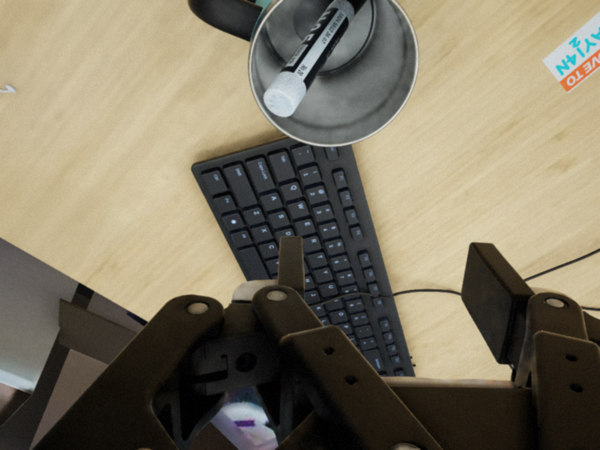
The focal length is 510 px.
<question>Quick one: depth of pixel (226, 114) (centimetres)? Leave out the unit.</question>
<answer>40</answer>
<question>Can you tell me whether the marker at pixel (330, 34) or pixel (321, 255) is closer to the camera?</question>
<answer>marker at pixel (330, 34)</answer>
<question>Which of these is closer to the viewer: pixel (476, 104) or pixel (315, 290)?</question>
<answer>pixel (476, 104)</answer>
<question>Would you say pixel (563, 239) or pixel (16, 36) is farther from the camera?</question>
<answer>pixel (563, 239)</answer>
<question>Estimate depth: pixel (212, 373). Measure in centimetres. Leave out the unit.</question>
<answer>12</answer>
